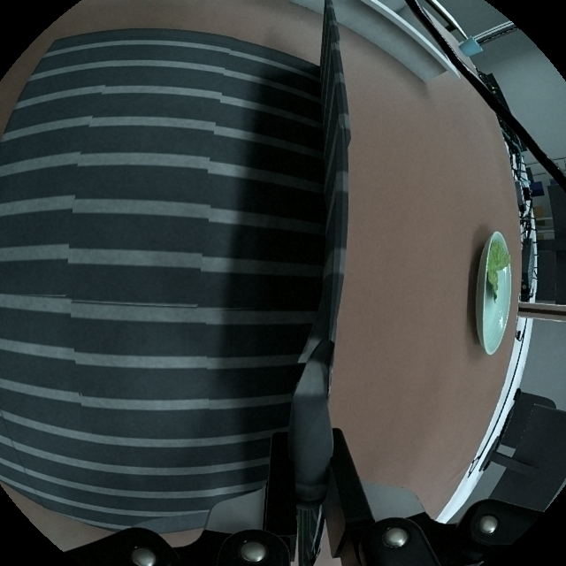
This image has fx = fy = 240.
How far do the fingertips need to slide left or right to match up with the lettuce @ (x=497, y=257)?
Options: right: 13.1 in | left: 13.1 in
right: 13.1 in
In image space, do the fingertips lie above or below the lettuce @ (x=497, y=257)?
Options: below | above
below
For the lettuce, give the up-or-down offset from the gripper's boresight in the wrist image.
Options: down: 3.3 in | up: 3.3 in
up: 3.3 in
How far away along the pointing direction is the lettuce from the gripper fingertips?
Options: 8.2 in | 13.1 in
8.2 in
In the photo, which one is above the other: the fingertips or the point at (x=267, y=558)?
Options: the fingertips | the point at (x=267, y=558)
the fingertips
